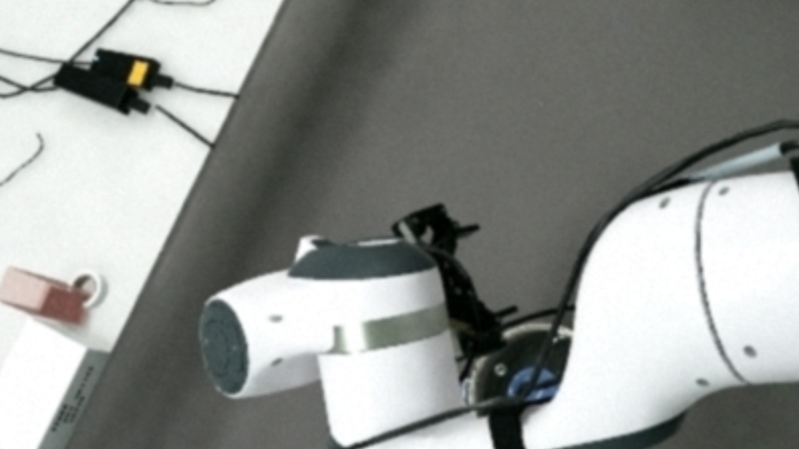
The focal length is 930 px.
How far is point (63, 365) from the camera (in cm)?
130.7
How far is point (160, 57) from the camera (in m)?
1.508
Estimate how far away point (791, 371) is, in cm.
45.8
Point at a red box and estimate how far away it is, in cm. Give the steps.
Position in the image: (17, 290)
Edge pixels: (0, 285), (90, 310)
Span in the image = sqrt((90 - 0)**2 + (310 - 285)**2) = 93 px
Actual span ~ 13.3 cm
Distance from the camera = focal length * actual span / span in the image = 930 * 13.3 / 93 = 133.0 cm
